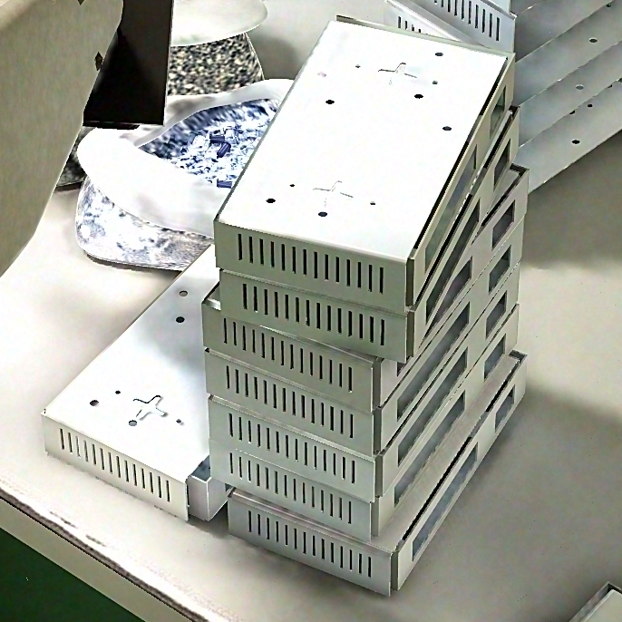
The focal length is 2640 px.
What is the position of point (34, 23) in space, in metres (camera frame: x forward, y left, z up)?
(0.975, 0.102, 0.106)

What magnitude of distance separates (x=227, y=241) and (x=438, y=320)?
0.112m

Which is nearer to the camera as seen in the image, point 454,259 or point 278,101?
point 454,259

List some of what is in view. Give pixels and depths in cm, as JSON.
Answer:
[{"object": "metal cover", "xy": [364, 376], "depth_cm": 106.9}, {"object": "metal housing", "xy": [168, 380], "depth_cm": 121.6}]

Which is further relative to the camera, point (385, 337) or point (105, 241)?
point (105, 241)

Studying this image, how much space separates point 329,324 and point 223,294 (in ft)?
0.148

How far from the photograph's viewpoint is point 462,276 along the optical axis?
1.140 metres

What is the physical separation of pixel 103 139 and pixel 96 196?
2.9cm

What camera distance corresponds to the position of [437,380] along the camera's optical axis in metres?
1.138

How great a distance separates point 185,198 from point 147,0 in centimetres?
15.1

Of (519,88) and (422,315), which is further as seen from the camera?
(519,88)

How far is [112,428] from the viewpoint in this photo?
1.195m

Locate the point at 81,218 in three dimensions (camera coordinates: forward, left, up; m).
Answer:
(1.326, 0.115, 0.047)

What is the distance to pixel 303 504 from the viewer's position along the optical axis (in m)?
1.150

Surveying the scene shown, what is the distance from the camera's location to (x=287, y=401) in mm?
1106

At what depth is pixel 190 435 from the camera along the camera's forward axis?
1191 mm

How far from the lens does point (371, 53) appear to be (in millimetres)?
1116

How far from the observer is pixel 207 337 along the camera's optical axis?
1106mm
